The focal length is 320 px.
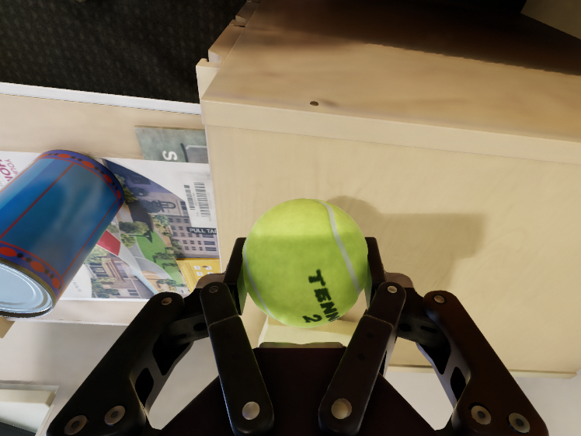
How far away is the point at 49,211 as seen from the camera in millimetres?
240

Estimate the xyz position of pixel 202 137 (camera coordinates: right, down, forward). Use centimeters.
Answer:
(-7.0, -6.5, 27.0)

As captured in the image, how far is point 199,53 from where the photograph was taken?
891 millimetres

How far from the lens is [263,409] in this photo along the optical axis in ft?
0.30

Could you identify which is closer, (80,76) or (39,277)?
(39,277)

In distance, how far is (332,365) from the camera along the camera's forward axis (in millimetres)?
108

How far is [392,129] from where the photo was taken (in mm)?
216

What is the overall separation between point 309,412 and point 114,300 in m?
0.42

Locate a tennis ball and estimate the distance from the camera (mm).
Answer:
(314, 254), 139 mm

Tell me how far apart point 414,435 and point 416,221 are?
0.21 meters

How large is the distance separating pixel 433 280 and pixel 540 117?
0.582 feet

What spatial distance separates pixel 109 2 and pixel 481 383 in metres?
1.05

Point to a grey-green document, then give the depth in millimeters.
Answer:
(193, 143), 274 millimeters

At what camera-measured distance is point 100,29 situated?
870mm

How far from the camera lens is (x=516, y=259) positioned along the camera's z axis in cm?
30.5

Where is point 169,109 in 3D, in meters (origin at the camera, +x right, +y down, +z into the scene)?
(-0.092, -0.084, 0.260)

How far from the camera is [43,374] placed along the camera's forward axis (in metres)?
0.53

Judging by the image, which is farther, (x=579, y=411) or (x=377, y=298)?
(x=579, y=411)

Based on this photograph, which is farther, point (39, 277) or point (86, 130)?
point (86, 130)

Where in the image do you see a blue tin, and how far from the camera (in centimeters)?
(5, 231), 21.8 centimeters
